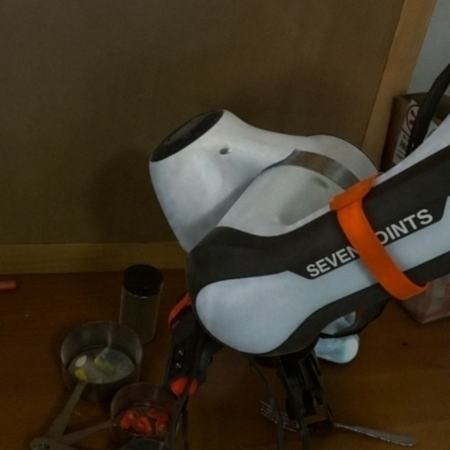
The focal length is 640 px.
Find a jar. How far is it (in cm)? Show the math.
Pixel: (143, 312)
Edge pixels: (120, 313), (156, 318)
Size in the image = √((156 - 120)² + (318 - 313)²) = 36 px
Physical size ≈ 4.2 cm
Distance = focal length · physical size / size in the image = 640 · 4.2 / 36 = 74.7 cm
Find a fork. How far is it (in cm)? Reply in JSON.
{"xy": [406, 441], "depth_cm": 70.9}
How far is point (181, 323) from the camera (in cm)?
61.7
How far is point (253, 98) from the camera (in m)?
0.759
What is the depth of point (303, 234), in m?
0.355
